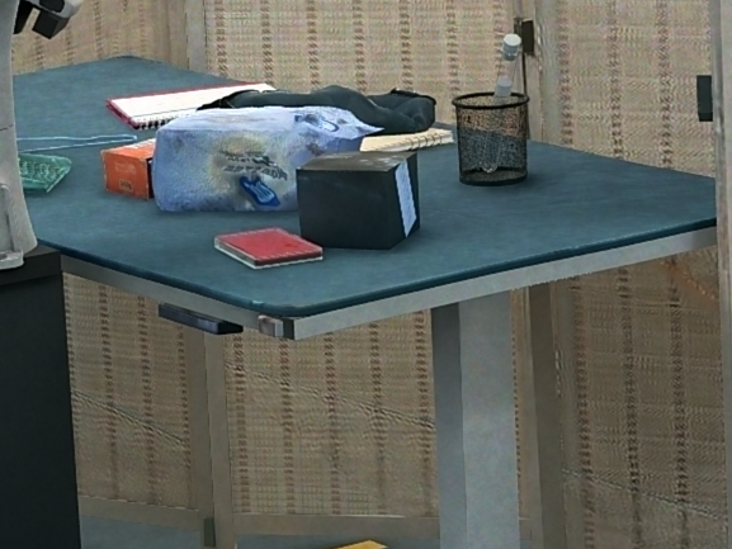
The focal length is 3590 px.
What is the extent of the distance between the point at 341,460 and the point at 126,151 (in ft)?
3.537

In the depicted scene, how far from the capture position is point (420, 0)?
499.1 cm

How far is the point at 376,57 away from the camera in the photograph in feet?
16.486

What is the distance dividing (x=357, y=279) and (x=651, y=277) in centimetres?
82.3

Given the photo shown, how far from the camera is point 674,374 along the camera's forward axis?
14.822 feet

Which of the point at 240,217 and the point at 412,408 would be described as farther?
the point at 412,408

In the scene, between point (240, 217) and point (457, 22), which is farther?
point (457, 22)

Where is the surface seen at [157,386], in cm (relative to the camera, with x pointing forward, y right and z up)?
(524.7, -30.4, -16.3)

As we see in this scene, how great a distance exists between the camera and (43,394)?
12.760 feet

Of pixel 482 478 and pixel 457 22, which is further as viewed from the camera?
pixel 457 22

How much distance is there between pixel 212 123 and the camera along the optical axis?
13.446 ft

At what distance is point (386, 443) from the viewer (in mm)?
5167

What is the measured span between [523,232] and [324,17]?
1156mm

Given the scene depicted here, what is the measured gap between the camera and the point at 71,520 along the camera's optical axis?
3937 millimetres

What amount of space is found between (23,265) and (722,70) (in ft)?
2.557

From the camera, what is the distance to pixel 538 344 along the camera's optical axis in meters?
4.569

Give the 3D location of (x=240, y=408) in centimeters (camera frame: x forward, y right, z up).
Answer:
(520.0, -18.2, -19.5)

